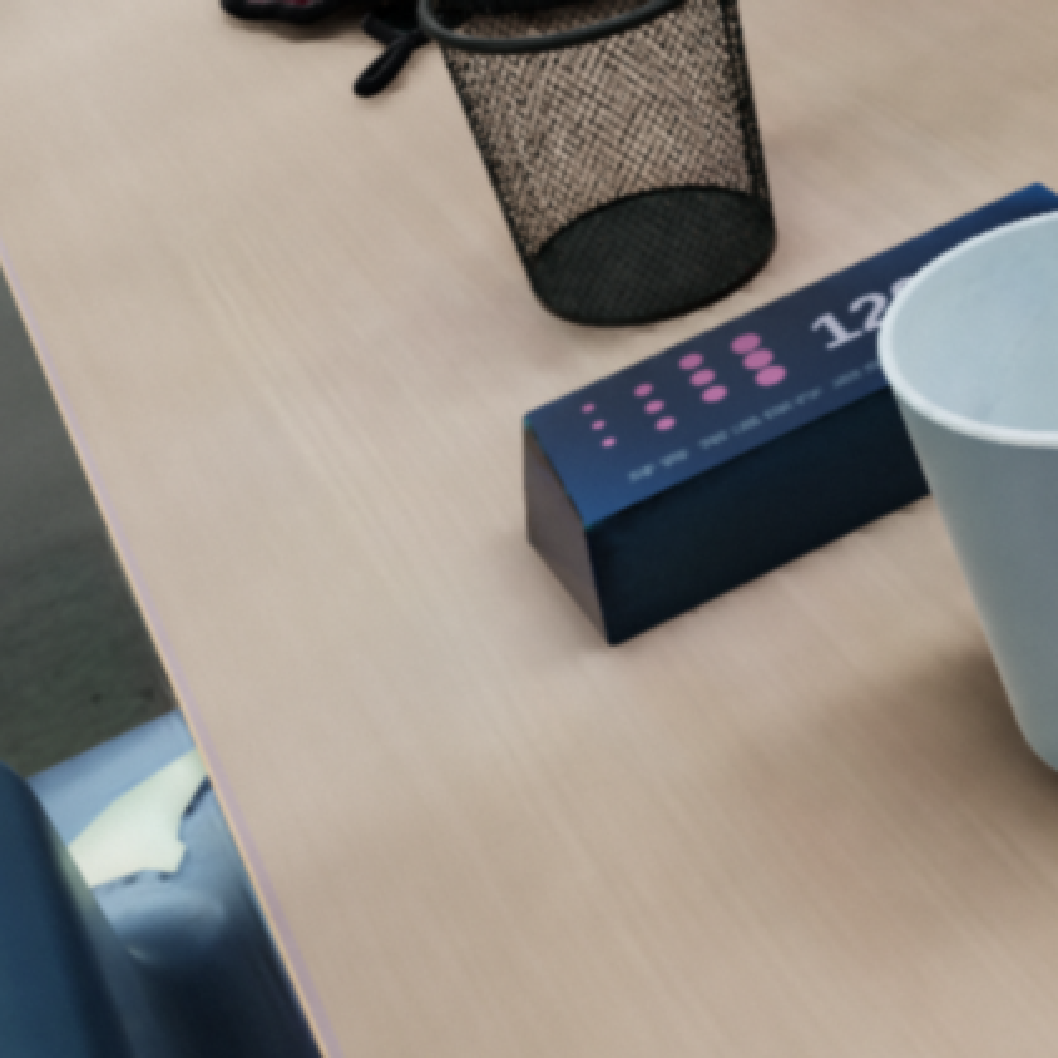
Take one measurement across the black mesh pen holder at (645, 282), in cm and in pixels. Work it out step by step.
True span ≈ 8.7 cm
Edges: (486, 171), (757, 124)
Apparent span = √((757 − 486)² + (171 − 124)²) = 275 px
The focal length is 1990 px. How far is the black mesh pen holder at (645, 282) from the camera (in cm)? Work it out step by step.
Depth = focal length × true span ÷ apparent span = 1990 × 8.7 ÷ 275 = 63.0 cm
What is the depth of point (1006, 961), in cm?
38.9
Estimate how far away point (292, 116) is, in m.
0.788
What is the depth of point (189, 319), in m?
0.676
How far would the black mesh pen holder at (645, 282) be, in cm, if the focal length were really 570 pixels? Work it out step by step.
Depth = focal length × true span ÷ apparent span = 570 × 8.7 ÷ 275 = 18.0 cm
